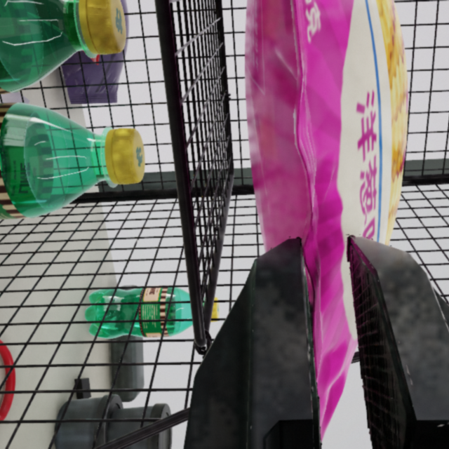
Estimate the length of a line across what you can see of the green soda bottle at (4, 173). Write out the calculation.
True span ≈ 5.9 cm
Endpoints: (1, 103), (6, 219)
Span in the image = √((6 - 1)² + (219 - 103)²) = 116 px
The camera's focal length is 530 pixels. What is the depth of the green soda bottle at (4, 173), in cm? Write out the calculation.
Distance from the camera = focal length · true span / span in the image = 530 · 5.9 / 116 = 27.0 cm
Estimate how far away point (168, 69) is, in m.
0.130
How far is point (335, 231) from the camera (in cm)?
10.8
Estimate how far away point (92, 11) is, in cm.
23.7
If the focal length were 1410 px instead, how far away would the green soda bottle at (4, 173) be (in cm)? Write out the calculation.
Distance from the camera = focal length · true span / span in the image = 1410 · 5.9 / 116 = 71.7 cm
